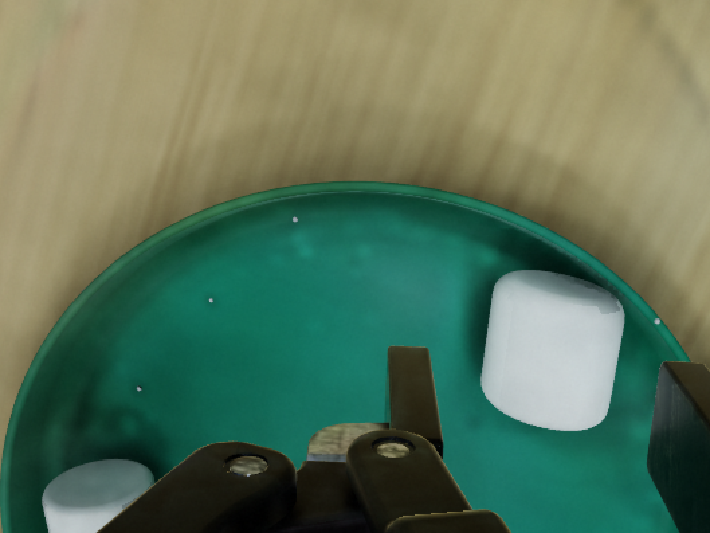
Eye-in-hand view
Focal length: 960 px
Q: Is it more than 100 millimeters from the camera to pixel (51,246)?
1. Yes
2. No
A: 1
Q: Is it more than 100 millimeters from the camera to pixel (407,145)?
1. No
2. Yes
A: 2
Q: Is it more than 260 millimeters from the camera to pixel (690,501)?
1. Yes
2. No
A: 2
Q: Is it more than 300 millimeters from the camera to pixel (526,387)?
1. Yes
2. No
A: 2
